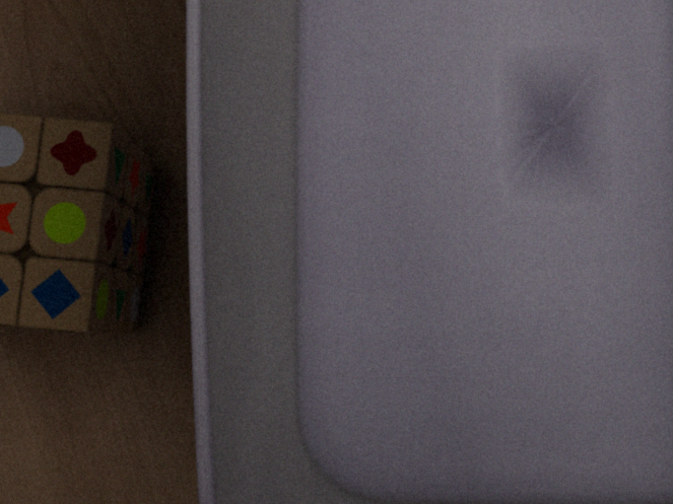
Between the surface at (x=378, y=420) and the surface at (x=353, y=352), the distance is 23 mm.
distance from the surface at (x=476, y=304) to the surface at (x=308, y=483) is roughly 80 mm
By my estimate, the surface at (x=476, y=304) is 282 mm from the camera.
The surface at (x=378, y=420) sits 278 mm from the camera.
Measured point to point, the surface at (x=24, y=89) and the surface at (x=475, y=393) are 179 mm apart.
The range from the camera to the surface at (x=24, y=89) is 297 mm.
